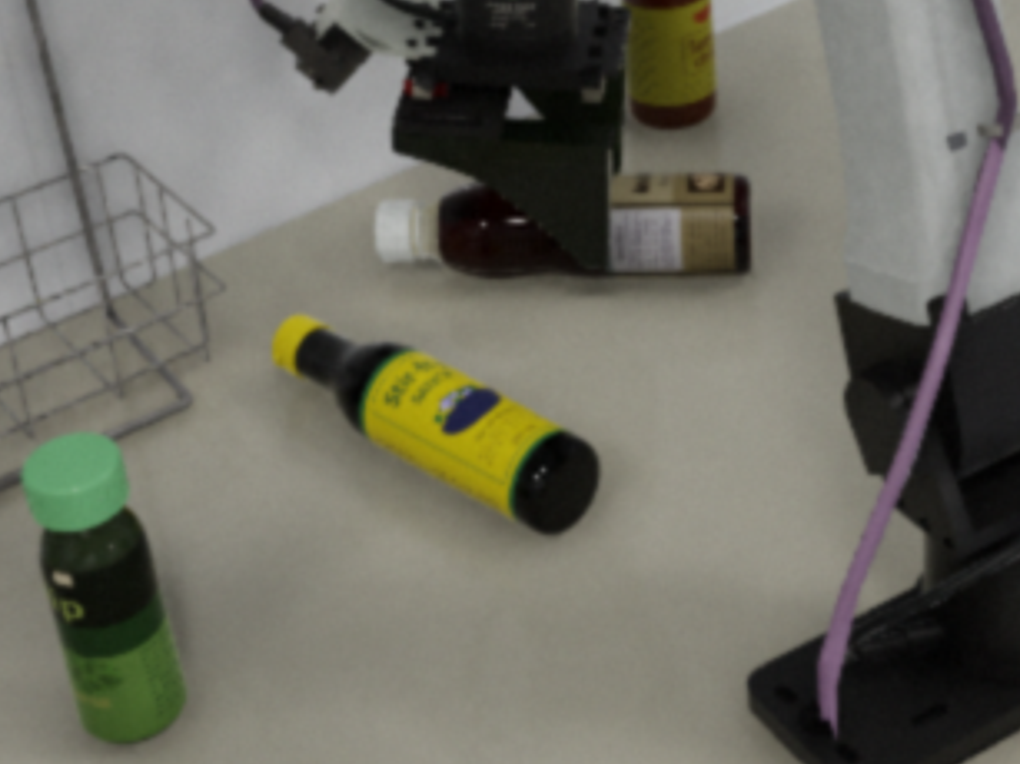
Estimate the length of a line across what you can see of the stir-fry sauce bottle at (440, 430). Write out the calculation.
Actual size ≈ 4.4 cm
Edges: (421, 467), (470, 378)
Size in the image = √((470 − 421)² + (467 − 378)²) = 102 px
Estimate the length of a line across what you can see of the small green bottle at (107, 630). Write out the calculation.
Actual size ≈ 4.1 cm
Edges: (60, 643), (168, 615)
Size in the image = √((168 − 60)² + (643 − 615)²) = 112 px
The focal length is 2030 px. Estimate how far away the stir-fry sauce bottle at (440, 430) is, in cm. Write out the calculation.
Distance from the camera = focal length × actual size / size in the image = 2030 × 4.4 / 102 = 87.6 cm
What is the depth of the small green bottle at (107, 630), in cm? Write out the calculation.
Distance from the camera = focal length × actual size / size in the image = 2030 × 4.1 / 112 = 74.3 cm
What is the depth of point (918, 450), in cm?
69.7
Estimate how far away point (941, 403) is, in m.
0.693
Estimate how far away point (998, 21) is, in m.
0.662
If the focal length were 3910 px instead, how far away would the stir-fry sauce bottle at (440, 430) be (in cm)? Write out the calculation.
Distance from the camera = focal length × actual size / size in the image = 3910 × 4.4 / 102 = 168.7 cm
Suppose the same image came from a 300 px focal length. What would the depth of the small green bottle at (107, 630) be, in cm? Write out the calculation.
Distance from the camera = focal length × actual size / size in the image = 300 × 4.1 / 112 = 11.0 cm
